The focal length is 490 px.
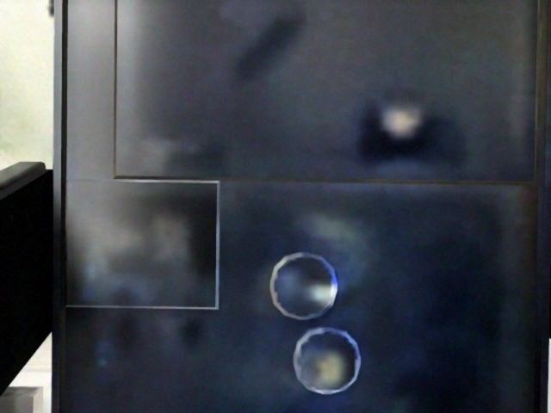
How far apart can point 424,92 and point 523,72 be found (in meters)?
0.01

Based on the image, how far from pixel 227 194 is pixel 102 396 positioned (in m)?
0.04

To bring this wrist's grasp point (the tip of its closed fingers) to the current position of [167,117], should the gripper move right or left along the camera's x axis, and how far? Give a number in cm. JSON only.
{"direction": "left", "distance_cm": 2.0}

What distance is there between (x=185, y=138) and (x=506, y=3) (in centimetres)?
5.1

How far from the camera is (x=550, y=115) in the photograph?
7.3cm

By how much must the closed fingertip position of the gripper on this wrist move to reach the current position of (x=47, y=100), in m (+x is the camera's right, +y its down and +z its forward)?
(-0.119, -0.059, 0.169)

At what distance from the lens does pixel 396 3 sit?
73 mm

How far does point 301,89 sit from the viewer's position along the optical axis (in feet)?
0.24

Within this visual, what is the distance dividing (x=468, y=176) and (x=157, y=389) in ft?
0.19

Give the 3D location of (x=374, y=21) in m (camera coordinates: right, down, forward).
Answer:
(0.015, -0.027, 0.073)

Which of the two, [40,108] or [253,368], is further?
[40,108]

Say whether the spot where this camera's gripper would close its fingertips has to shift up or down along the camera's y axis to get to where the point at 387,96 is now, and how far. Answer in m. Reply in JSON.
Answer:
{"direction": "up", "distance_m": 0.022}

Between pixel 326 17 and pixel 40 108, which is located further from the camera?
pixel 40 108

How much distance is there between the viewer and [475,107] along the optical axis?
0.07 m

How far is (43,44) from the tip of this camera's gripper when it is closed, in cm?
22.3

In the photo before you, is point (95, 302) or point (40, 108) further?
point (40, 108)

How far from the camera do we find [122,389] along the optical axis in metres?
0.07

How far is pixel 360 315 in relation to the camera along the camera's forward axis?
0.244 ft

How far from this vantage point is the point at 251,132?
7.3 cm

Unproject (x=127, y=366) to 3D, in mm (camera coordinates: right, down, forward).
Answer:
(-22, 24, 75)

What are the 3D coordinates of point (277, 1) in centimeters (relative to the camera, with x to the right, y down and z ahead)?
(0.0, -3.0, 7.3)

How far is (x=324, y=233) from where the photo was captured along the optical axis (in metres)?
0.07

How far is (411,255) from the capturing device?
74 mm

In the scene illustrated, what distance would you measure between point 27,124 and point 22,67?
28mm

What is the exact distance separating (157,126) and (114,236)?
0.02 meters
